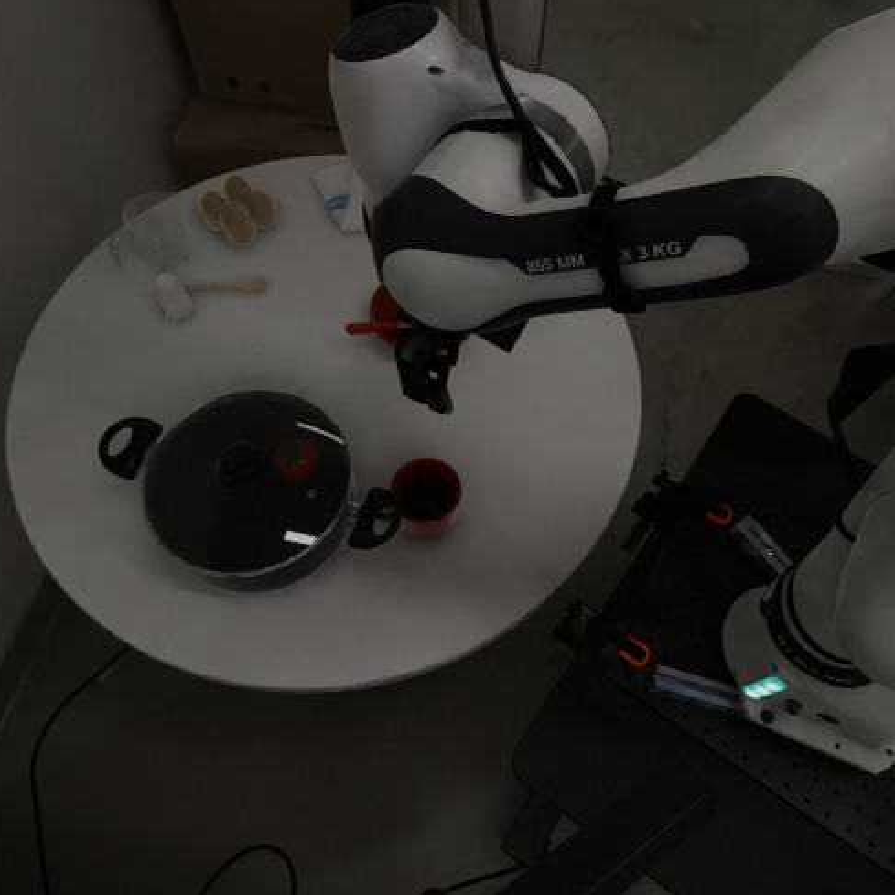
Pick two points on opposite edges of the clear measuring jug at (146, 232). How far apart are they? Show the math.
Real span ≈ 9.9 cm
Edges: (144, 194), (149, 259)
Span in the image = sqrt((149 - 144)^2 + (259 - 194)^2) = 65 px
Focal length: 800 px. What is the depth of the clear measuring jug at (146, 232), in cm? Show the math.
Depth = focal length * real span / span in the image = 800 * 9.9 / 65 = 121.8 cm
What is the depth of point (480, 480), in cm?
112.4
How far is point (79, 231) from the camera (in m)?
1.53
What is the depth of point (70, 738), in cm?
158.9
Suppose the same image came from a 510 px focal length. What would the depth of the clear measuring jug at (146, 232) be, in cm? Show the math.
Depth = focal length * real span / span in the image = 510 * 9.9 / 65 = 77.7 cm
